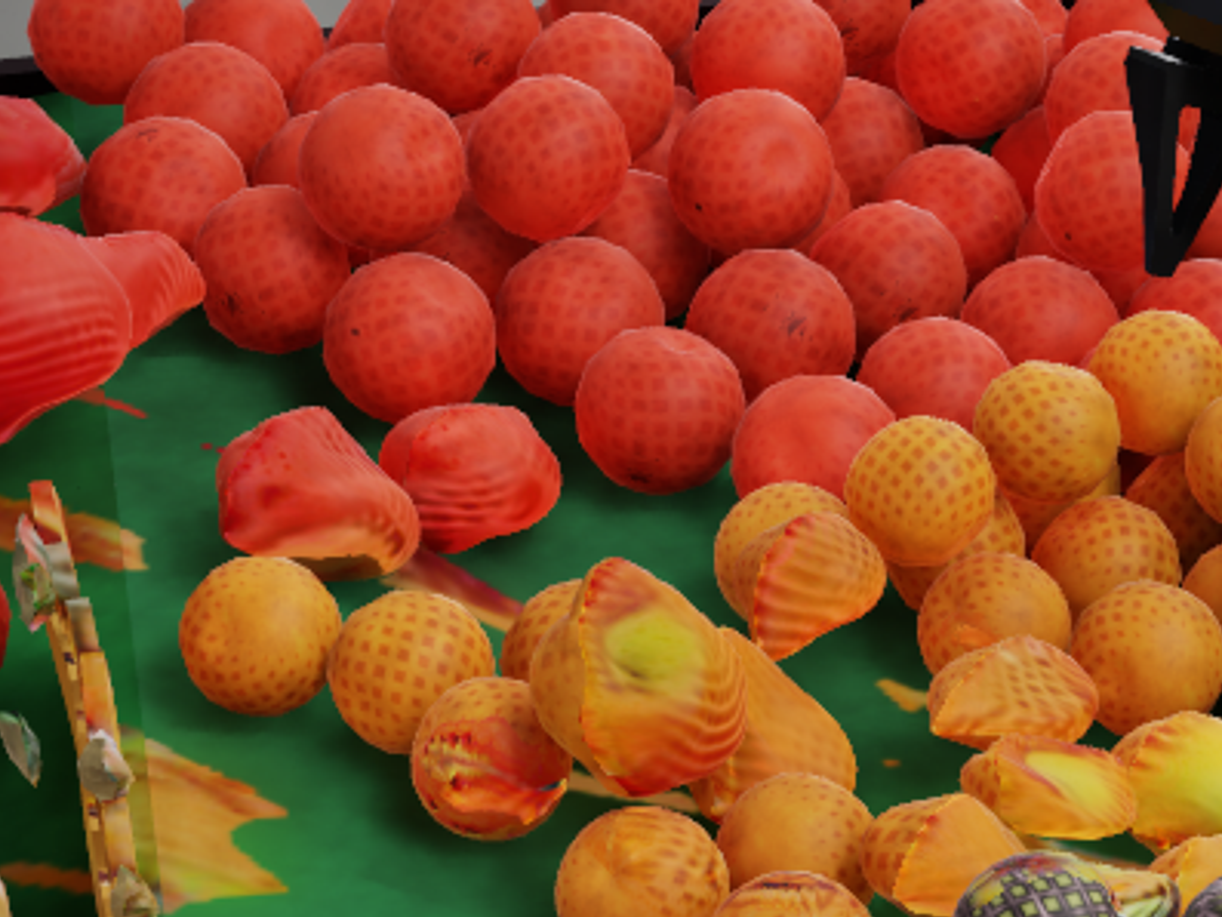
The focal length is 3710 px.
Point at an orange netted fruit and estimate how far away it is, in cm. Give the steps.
Position in the image: (644, 721)
Opposite edges: (566, 615), (719, 768)
Size in the image = √((719 − 566)² + (768 − 615)²) = 216 px
Real size ≈ 8.8 cm
Depth = focal length × real size / size in the image = 3710 × 8.8 / 216 = 151.1 cm
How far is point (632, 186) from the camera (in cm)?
188.4
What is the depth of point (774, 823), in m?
1.48
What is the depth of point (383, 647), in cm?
155.7
